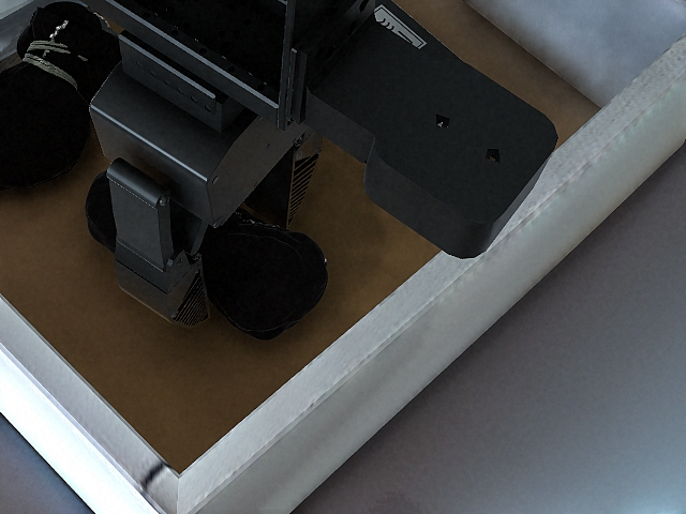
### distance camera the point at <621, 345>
63.4 centimeters.

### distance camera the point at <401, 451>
60.3 centimeters.

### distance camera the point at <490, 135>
43.5 centimeters.

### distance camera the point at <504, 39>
71.1 centimeters.

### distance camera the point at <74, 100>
63.7 centimeters.

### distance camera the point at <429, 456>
60.2 centimeters.

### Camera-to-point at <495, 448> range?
60.6 centimeters.

